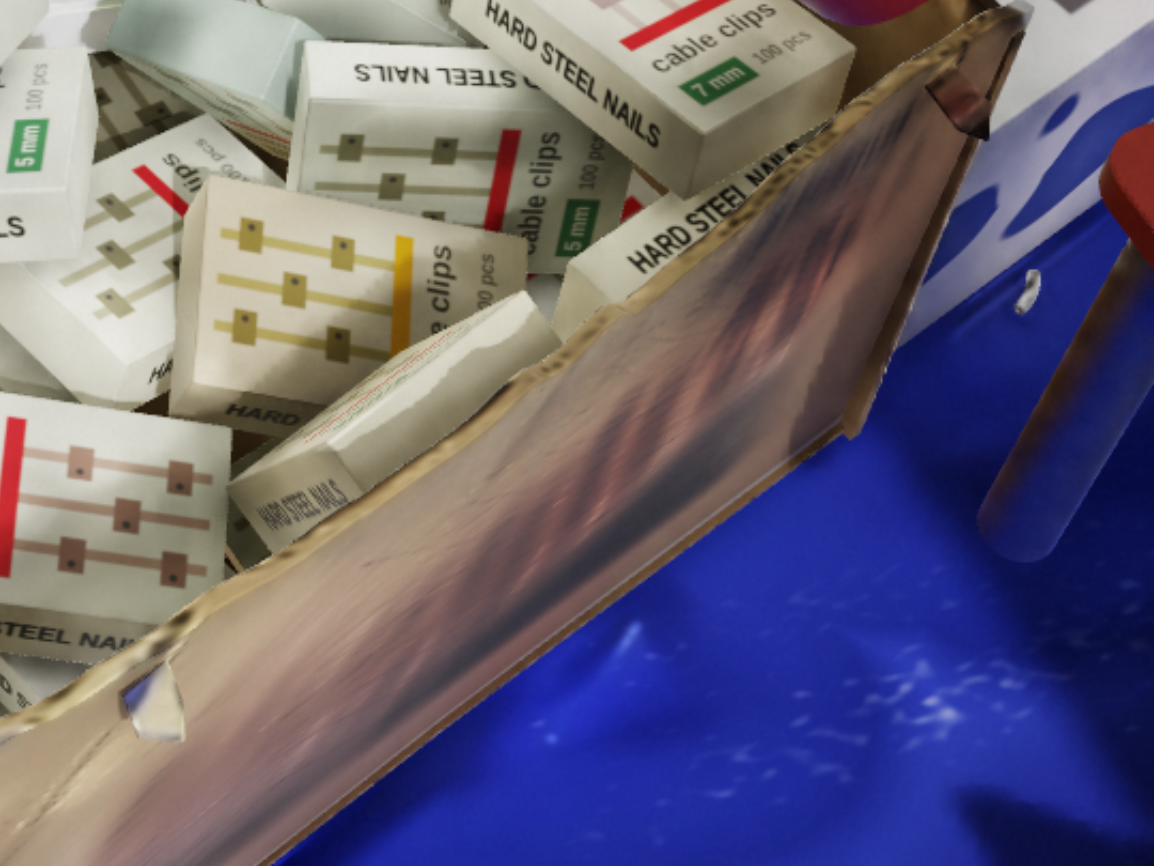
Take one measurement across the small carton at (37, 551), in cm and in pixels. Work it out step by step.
Actual size: about 6.6 cm
Edges: (23, 653), (59, 402)
Apparent size = sqrt((59 - 23)^2 + (653 - 402)^2) = 254 px
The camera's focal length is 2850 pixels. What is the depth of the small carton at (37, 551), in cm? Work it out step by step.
Distance from the camera = focal length * actual size / apparent size = 2850 * 6.6 / 254 = 74.1 cm
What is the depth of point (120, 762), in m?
0.614
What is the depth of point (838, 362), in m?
0.821
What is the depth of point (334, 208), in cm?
77.2
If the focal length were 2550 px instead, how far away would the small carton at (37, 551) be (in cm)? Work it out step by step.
Distance from the camera = focal length * actual size / apparent size = 2550 * 6.6 / 254 = 66.3 cm
